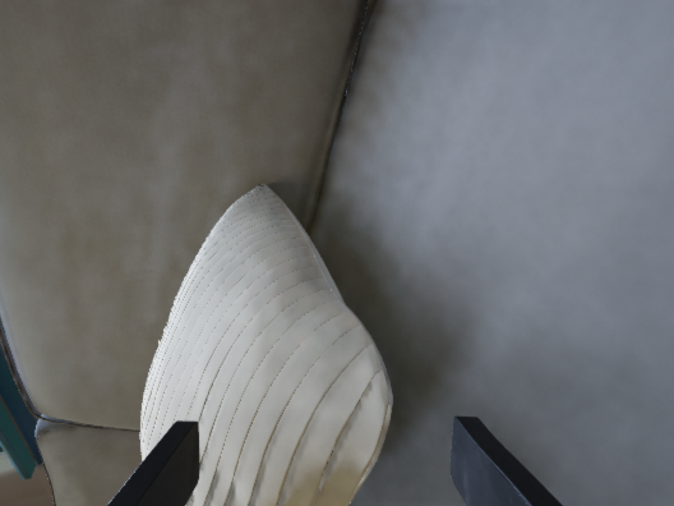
| point <271, 142> range from camera (m) | 0.28 |
| greater camera distance (point <234, 138>, point <119, 475>) | point <119, 475> |
| range point <229, 136> to point <119, 475> (m) | 0.87 |
| camera range to point <361, 352> (m) | 0.11 |
